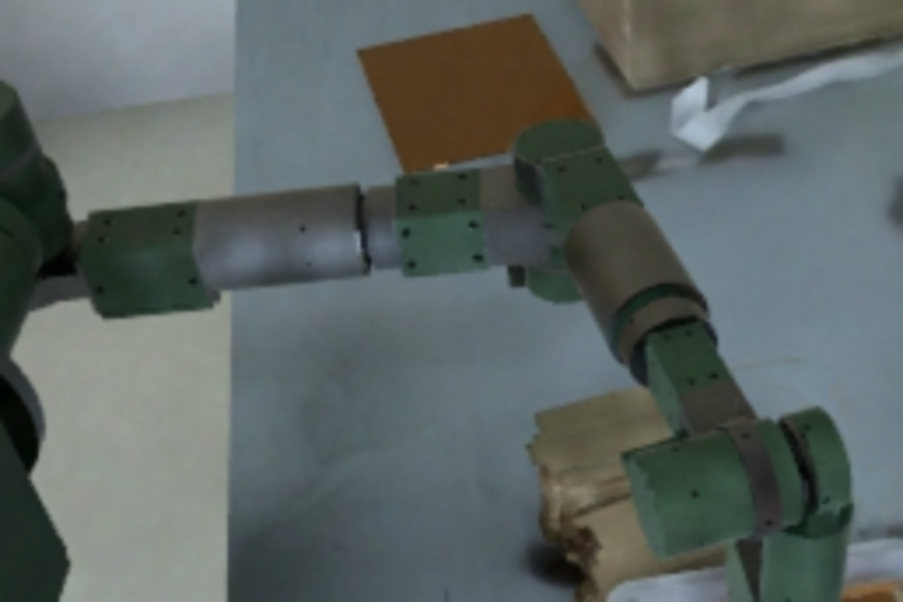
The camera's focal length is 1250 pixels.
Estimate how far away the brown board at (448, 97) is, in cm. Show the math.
Actual size ≈ 23.8 cm
Edges: (381, 112), (566, 71)
Size in pixels = √((566 − 381)² + (112 − 71)²) = 189 px
Distance = focal length × actual size ÷ size in pixels = 1250 × 23.8 ÷ 189 = 157.4 cm
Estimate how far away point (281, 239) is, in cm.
85.7
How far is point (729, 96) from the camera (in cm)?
148.8
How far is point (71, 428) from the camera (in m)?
2.286
